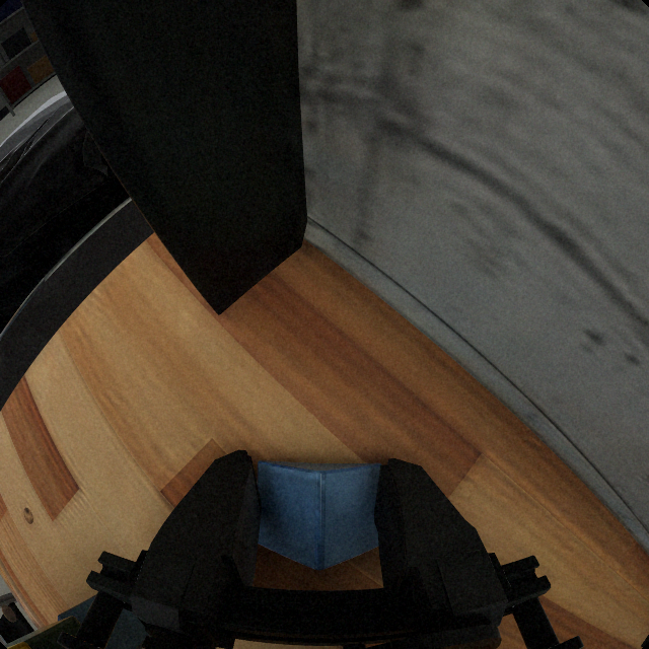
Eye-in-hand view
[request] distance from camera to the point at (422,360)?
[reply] 10.5 cm
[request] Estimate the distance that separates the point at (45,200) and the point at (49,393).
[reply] 13.5 cm
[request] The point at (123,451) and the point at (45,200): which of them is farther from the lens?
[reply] the point at (45,200)
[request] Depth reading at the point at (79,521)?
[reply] 8.0 cm
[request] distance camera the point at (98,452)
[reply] 9.1 cm
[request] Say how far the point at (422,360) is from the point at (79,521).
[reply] 15.0 cm
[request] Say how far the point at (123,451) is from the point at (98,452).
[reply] 1.3 cm
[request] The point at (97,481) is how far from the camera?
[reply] 8.7 cm
